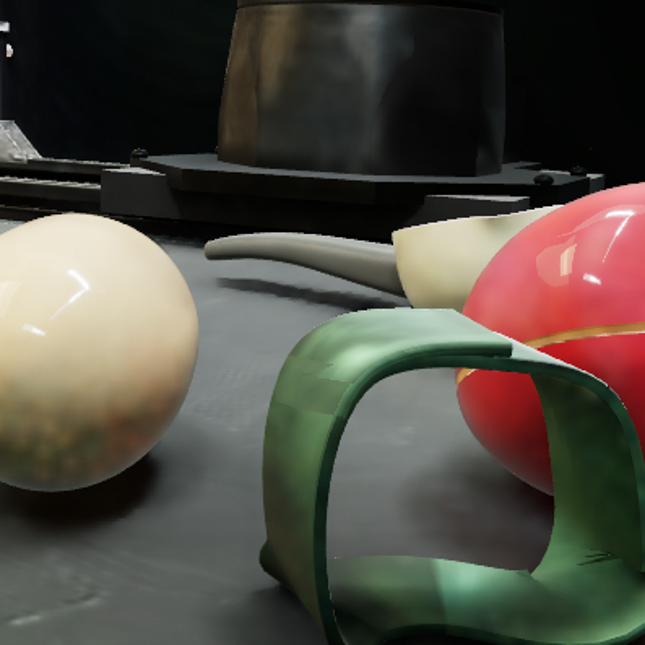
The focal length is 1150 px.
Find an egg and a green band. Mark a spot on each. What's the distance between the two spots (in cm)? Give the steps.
Egg: pixel (43, 314), depth ~ 16.5 cm
Green band: pixel (597, 561), depth ~ 15.4 cm
Gap in the image plane ~ 8.3 cm
Depth gap = 16.5 - 15.4 = 1.1 cm
Total distance = sqrt(gap in the image plane**2 + depth gap**2) = sqrt(8.3**2 + 1.1**2) = 8.4 cm
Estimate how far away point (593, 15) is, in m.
0.654
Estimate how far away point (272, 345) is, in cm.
31.2
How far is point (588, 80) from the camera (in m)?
0.664
